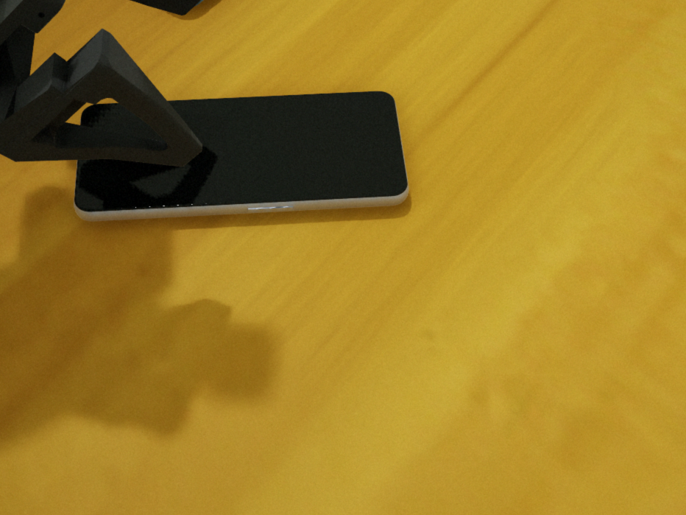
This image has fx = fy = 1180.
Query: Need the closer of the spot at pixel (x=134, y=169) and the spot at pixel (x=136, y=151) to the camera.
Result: the spot at pixel (x=136, y=151)
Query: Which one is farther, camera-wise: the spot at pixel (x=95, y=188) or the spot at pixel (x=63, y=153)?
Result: the spot at pixel (x=95, y=188)
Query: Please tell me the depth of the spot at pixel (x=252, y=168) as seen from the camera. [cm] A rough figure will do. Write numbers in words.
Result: fifty-eight centimetres
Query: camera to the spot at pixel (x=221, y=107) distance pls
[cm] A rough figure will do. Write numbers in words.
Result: sixty-one centimetres
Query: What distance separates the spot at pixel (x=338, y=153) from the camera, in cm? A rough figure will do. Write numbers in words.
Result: fifty-nine centimetres
